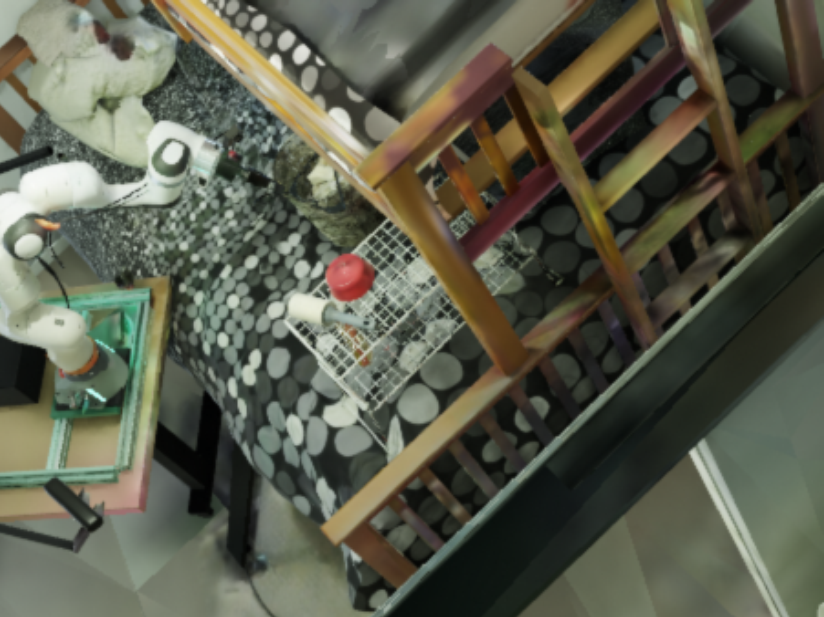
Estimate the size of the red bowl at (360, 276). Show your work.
Actual size ≈ 11.5 cm
Edges: (325, 277), (374, 277)
Apparent size = 374 - 325 = 49 px
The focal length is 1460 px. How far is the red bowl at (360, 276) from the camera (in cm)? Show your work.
Depth = focal length × actual size / apparent size = 1460 × 11.5 / 49 = 342.7 cm
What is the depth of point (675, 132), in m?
3.12
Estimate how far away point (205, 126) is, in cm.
435.7
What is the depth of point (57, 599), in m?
4.78
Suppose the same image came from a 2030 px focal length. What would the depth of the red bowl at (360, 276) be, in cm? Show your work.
Depth = focal length × actual size / apparent size = 2030 × 11.5 / 49 = 476.4 cm
